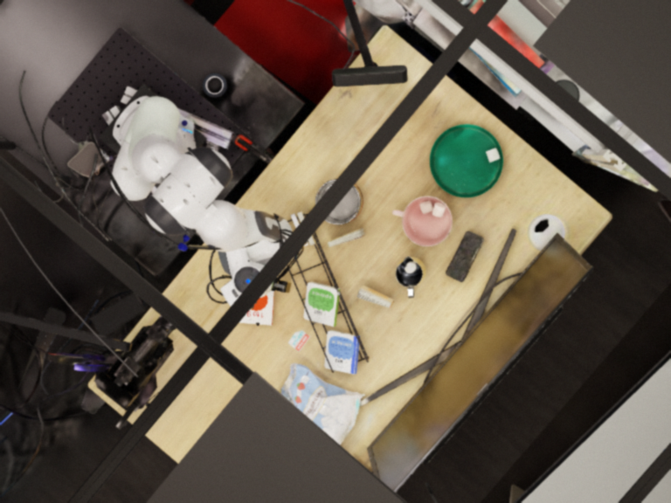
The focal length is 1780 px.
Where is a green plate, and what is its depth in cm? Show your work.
Pixel: (453, 170)
Endpoints: (429, 160), (503, 160)
Size in pixels = 503 − 429 = 74 px
True size ≈ 18.5 cm
Depth = focal length × true size / size in pixels = 1780 × 18.5 / 74 = 445.0 cm
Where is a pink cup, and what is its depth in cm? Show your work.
Pixel: (412, 224)
Endpoints: (405, 234), (448, 206)
Size in pixels = √((448 − 405)² + (234 − 206)²) = 51 px
True size ≈ 13.0 cm
Depth = focal length × true size / size in pixels = 1780 × 13.0 / 51 = 453.7 cm
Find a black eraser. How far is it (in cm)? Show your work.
Pixel: (466, 252)
Endpoints: (453, 279), (476, 234)
Size in pixels = √((476 − 453)² + (279 − 234)²) = 51 px
True size ≈ 12.8 cm
Depth = focal length × true size / size in pixels = 1780 × 12.8 / 51 = 446.7 cm
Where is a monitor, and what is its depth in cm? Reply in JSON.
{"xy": [480, 352], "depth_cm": 428.8}
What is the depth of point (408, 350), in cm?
456.7
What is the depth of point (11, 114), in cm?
467.6
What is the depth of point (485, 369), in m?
4.157
